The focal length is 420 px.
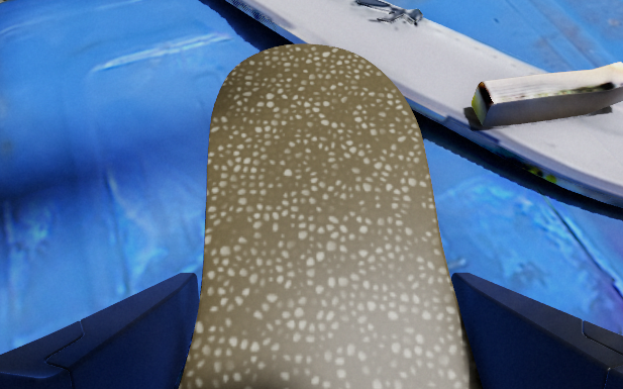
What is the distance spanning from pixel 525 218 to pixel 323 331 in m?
0.090

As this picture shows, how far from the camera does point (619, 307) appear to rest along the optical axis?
5.23 inches

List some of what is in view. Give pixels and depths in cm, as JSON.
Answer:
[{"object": "small pale block", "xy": [578, 86], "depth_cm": 14.6}]

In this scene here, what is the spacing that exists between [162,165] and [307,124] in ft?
0.203

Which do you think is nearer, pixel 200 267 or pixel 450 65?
pixel 200 267

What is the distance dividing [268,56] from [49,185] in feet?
0.299

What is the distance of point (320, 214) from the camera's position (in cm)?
11.3

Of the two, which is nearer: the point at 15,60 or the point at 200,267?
the point at 200,267

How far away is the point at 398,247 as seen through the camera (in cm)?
10.9

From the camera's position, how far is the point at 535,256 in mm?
141

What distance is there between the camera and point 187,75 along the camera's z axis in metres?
0.180

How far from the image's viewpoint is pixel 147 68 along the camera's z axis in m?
0.181

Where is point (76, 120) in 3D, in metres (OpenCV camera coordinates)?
(-0.093, -0.029, 0.166)

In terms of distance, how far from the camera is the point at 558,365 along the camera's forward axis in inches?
2.76

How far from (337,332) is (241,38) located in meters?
0.143

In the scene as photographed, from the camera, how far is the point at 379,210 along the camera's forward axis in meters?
0.114

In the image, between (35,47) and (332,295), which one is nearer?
(332,295)

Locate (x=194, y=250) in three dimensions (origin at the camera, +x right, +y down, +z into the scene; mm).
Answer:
(-39, 18, 140)
